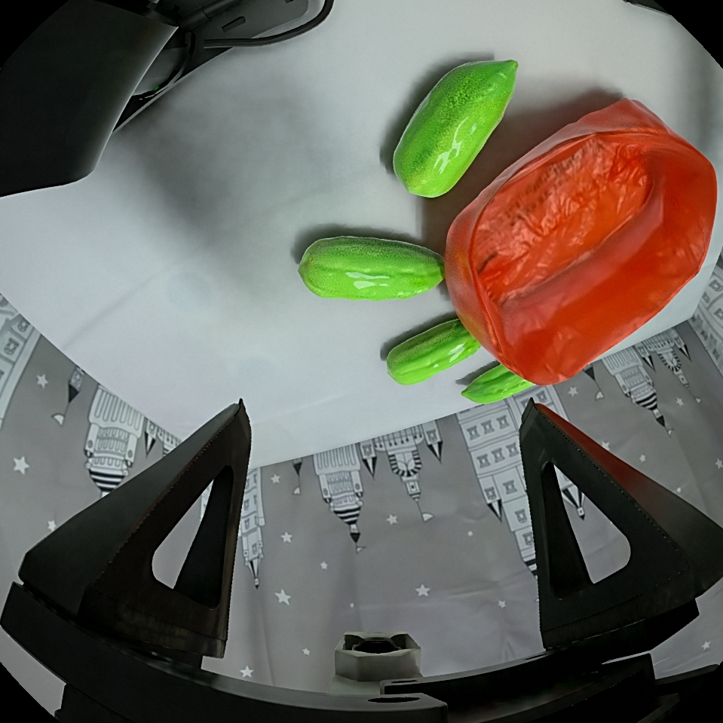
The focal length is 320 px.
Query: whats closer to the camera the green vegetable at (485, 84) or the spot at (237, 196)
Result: The green vegetable at (485, 84) is nearer.
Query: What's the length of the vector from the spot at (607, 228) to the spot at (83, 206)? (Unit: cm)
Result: The distance is about 50.9 cm.
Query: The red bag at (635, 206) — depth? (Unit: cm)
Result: The depth is 23.7 cm.
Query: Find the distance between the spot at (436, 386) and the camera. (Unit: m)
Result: Roughly 0.445 m from the viewpoint.
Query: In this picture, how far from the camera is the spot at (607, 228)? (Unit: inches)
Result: The depth is 10.3 in.
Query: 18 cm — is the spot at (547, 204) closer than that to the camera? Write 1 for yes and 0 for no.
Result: 0
